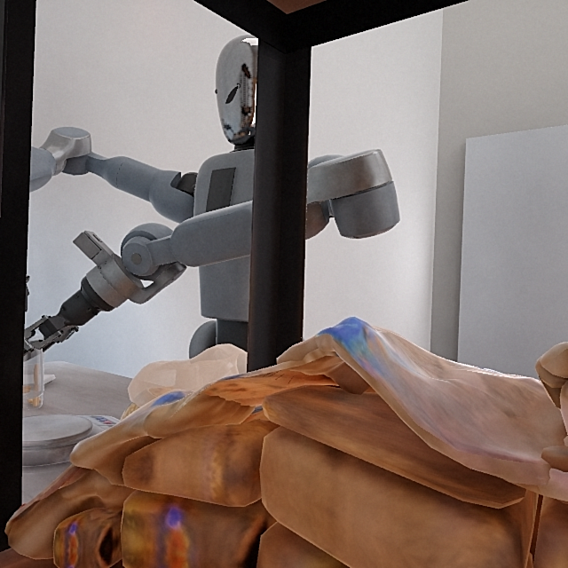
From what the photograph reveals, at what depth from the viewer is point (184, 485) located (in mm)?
283

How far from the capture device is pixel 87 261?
5.277 feet

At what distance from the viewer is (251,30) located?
0.493m

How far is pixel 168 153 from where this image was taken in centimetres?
184.4

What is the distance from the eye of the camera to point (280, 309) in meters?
0.545

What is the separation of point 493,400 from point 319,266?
243.1cm

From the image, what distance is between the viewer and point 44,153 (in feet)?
4.048

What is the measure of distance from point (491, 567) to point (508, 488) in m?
0.026

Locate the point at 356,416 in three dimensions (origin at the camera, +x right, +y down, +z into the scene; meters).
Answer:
(0.034, 0.063, 0.245)

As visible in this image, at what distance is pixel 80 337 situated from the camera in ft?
5.245

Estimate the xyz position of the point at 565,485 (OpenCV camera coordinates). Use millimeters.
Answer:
(85, 61, 155)

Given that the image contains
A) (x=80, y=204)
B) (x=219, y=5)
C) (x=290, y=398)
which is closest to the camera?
(x=290, y=398)

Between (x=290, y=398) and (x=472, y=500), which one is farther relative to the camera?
(x=290, y=398)

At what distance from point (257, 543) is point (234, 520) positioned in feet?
0.060

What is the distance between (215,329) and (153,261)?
17.65 inches

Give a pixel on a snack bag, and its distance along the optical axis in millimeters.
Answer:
(478, 437), 186 millimeters

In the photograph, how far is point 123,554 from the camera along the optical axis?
0.977 feet

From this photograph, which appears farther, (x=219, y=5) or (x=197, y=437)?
(x=219, y=5)
